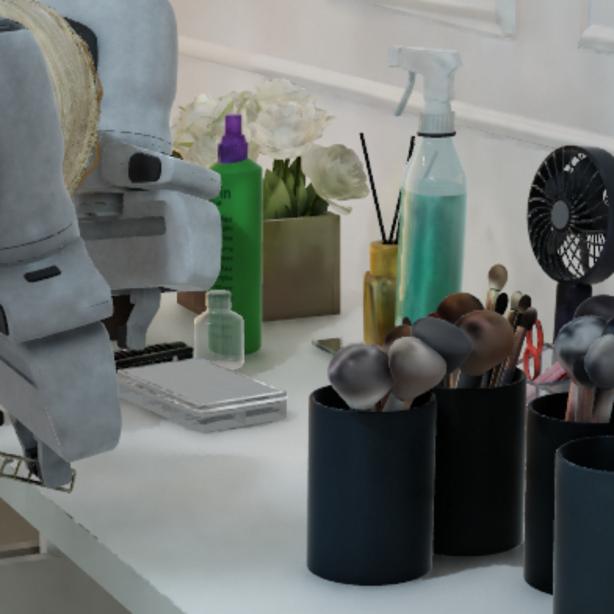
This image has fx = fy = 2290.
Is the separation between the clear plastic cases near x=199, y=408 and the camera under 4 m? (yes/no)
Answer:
Yes
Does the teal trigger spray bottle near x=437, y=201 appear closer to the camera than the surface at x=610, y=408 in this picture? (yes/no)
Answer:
No
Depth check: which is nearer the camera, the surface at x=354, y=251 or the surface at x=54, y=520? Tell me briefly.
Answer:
Pretty sure it's the surface at x=54, y=520.
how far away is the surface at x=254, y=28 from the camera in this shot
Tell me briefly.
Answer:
The surface at x=254, y=28 sits about 2.66 m away.
